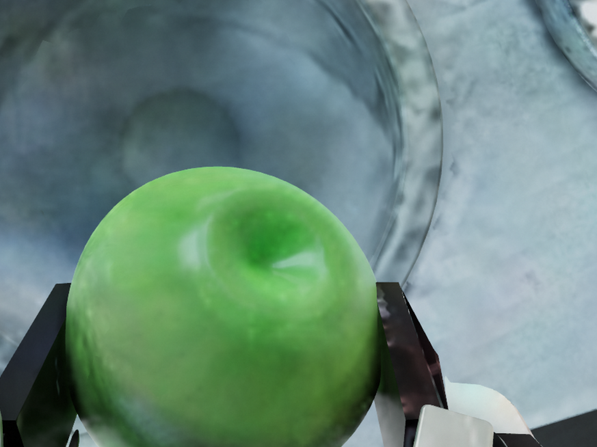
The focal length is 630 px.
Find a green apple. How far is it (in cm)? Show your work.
Location: (247, 283)
Opposite edges: (65, 334), (380, 334)
Apparent size = 380 − 65 = 315 px
Real size ≈ 5.6 cm
Depth = focal length × real size ÷ apparent size = 630 × 5.6 ÷ 315 = 11.2 cm
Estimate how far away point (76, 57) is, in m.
0.233
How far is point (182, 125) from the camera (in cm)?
24.8
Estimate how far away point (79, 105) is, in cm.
23.9
